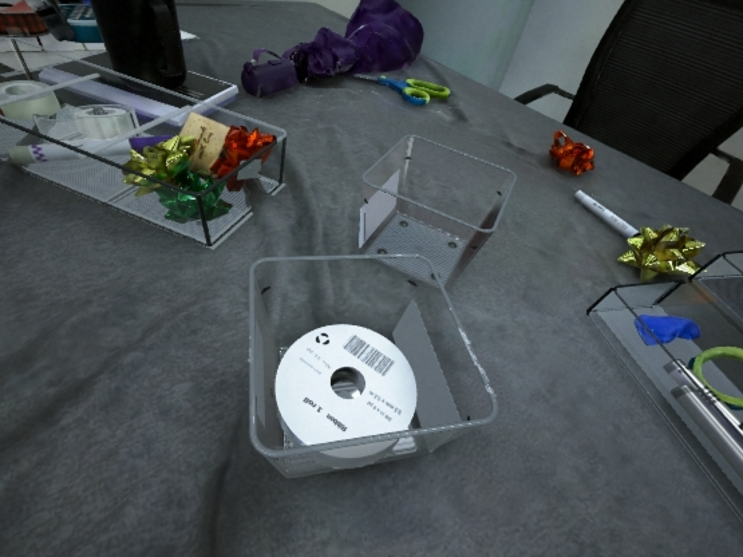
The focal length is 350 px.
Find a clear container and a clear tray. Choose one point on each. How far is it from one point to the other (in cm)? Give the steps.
Clear container: at (434, 344), depth ~ 19.2 cm
Clear tray: at (26, 60), depth ~ 38.4 cm
Gap in the image plane ~ 49.4 cm
Depth gap = 38.4 - 19.2 = 19.2 cm
Straight-line distance = sqrt(gap in the image plane**2 + depth gap**2) = sqrt(49.4**2 + 19.2**2) = 53.0 cm
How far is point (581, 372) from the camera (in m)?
0.262
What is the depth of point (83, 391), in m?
0.198
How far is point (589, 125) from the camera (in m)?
1.134
